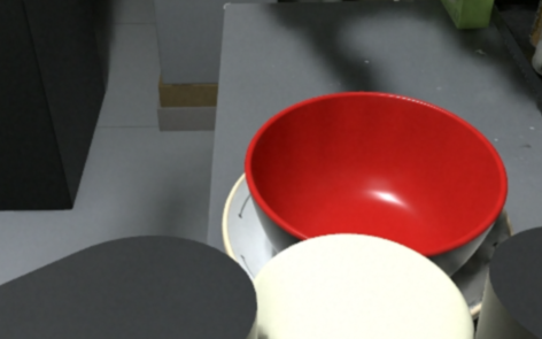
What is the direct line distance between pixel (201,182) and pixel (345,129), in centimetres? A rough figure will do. 129 centimetres
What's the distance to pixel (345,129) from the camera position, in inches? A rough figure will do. 20 inches
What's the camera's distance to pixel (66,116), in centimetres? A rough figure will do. 165 centimetres
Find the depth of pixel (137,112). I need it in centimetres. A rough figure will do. 203 centimetres
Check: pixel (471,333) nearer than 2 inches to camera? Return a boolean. false
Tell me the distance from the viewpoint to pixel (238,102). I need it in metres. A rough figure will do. 0.65 metres
